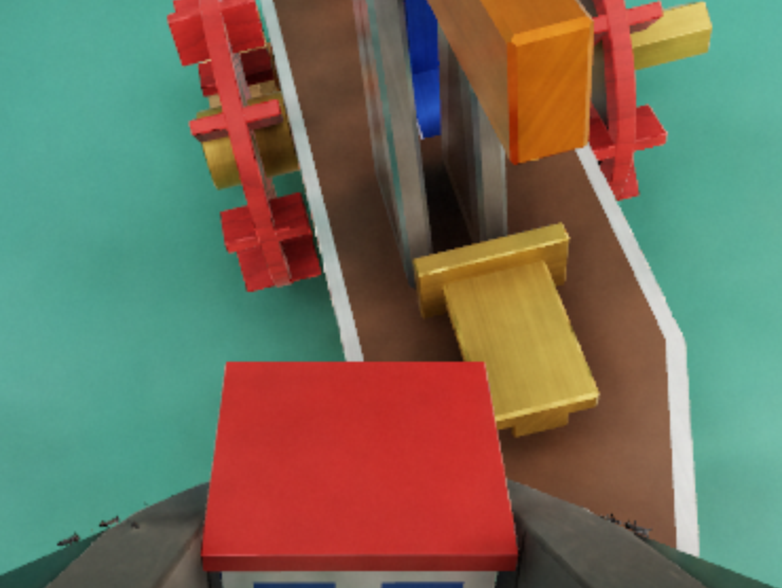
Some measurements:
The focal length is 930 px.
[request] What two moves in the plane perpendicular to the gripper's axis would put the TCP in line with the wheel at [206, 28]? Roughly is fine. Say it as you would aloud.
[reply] Three centimetres to the left / five centimetres up
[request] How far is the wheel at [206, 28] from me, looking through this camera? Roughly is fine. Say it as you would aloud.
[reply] Eighteen centimetres
